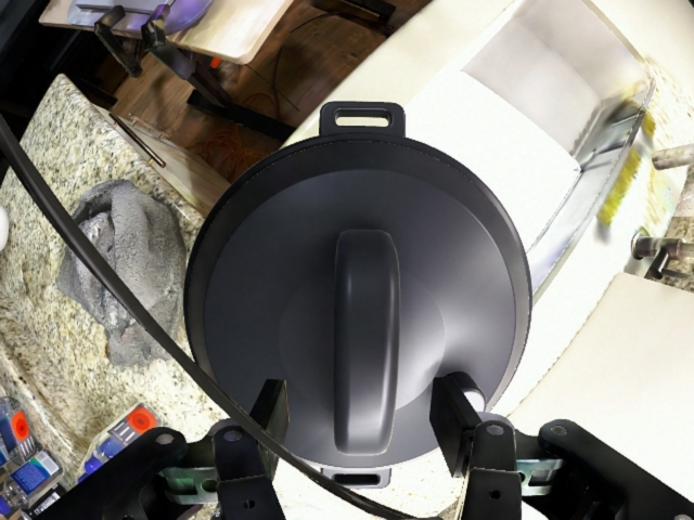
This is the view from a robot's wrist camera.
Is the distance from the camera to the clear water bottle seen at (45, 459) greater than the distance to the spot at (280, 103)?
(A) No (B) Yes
A
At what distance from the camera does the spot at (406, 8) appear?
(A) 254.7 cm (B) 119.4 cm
B
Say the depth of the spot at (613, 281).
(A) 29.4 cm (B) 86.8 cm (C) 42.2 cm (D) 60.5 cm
C
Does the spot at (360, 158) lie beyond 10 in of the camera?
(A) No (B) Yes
A
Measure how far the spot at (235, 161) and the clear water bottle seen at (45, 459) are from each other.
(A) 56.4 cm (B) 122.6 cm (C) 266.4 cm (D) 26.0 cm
B
